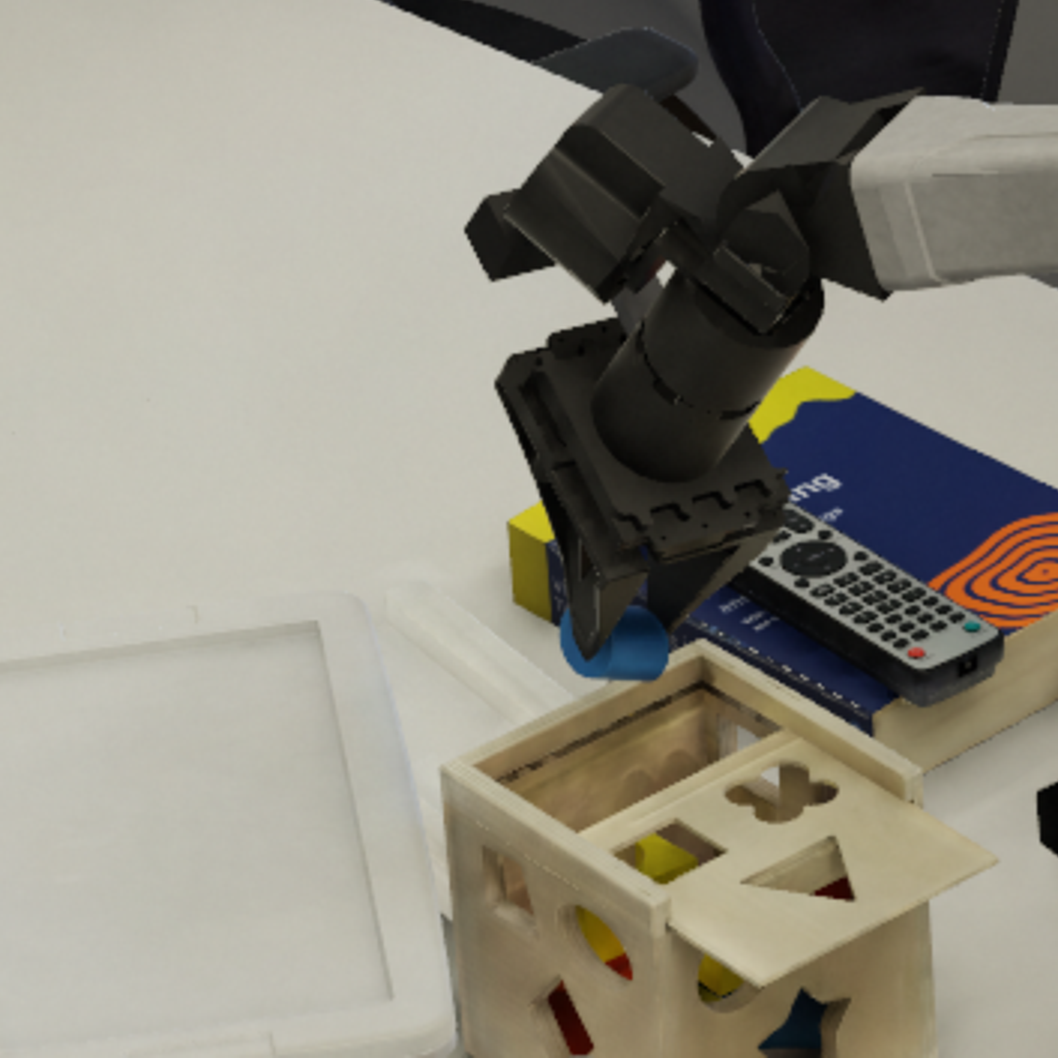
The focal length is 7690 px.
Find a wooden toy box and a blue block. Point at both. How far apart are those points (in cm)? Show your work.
Wooden toy box: at (852, 813), depth ≈ 307.6 cm
Blue block: at (624, 660), depth ≈ 306.6 cm
Gap across the image ≈ 11.0 cm
Depth gap = 307.6 - 306.6 = 1.0 cm
Straight-line distance = √(gap across the image² + depth gap²) = √(11.0² + 1.0²) = 11.0 cm
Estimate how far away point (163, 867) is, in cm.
310.3
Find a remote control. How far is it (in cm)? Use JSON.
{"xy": [852, 621], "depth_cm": 331.1}
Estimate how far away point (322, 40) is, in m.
3.954
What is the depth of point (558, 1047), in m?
3.127
